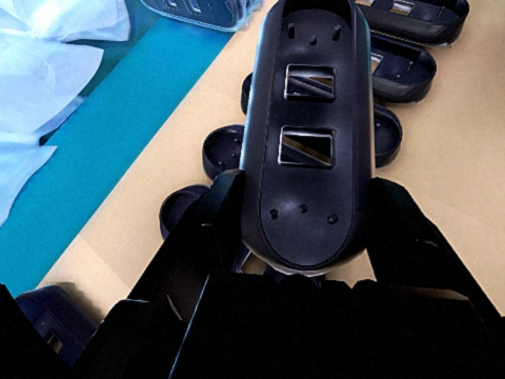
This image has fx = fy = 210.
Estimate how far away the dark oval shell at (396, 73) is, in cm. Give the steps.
True size ~ 5.3 cm
Endpoints: (388, 101), (406, 43)
Size in the image = sqrt((406 - 388)**2 + (101 - 43)**2) = 61 px
Distance from the camera = focal length * true size / size in the image = 210 * 5.3 / 61 = 18.2 cm
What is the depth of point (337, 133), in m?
0.105
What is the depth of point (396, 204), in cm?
6.7
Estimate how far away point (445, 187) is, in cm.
15.9
